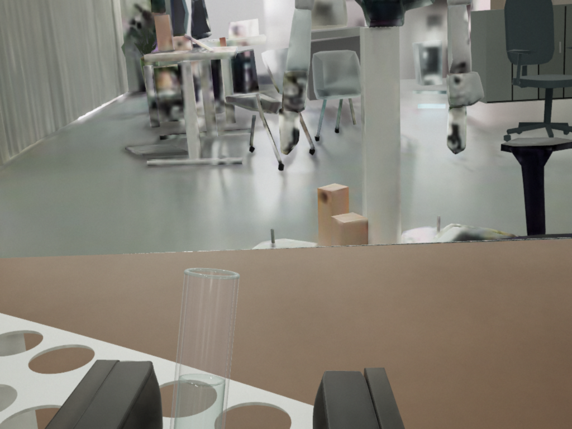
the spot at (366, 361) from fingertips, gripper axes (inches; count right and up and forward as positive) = +2.4, -3.7, +10.1
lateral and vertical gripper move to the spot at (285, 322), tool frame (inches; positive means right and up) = +0.3, -3.5
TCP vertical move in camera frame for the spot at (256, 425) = down
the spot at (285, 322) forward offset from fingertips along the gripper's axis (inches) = 12.5
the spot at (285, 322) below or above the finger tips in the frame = above
